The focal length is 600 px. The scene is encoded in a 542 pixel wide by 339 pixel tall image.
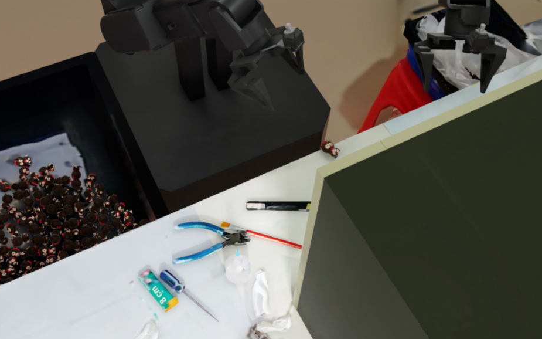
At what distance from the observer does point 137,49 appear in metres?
1.15

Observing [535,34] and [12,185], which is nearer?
[535,34]

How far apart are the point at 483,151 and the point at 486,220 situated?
0.275 ft

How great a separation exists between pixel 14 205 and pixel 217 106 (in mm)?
657

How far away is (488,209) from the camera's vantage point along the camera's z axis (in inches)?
23.86

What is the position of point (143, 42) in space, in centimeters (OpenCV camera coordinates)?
(-23.8, -23.6, 111.6)

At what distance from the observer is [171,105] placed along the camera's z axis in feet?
5.90

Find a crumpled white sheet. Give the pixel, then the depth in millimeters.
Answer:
(285, 325), 956 millimeters

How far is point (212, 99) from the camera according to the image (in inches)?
71.44

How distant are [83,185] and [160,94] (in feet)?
1.60

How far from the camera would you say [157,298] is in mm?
967

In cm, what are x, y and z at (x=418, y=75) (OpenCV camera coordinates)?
(39.2, -24.8, 158.9)

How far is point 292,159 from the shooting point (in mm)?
1828

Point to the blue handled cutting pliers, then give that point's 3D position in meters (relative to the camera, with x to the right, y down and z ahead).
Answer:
(237, 239), at (-0.057, 0.119, 1.024)

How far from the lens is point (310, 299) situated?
2.844 ft

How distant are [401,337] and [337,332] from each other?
0.22 metres

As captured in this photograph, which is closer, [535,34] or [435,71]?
[535,34]

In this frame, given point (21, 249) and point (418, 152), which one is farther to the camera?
point (21, 249)

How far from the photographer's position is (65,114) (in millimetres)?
1524
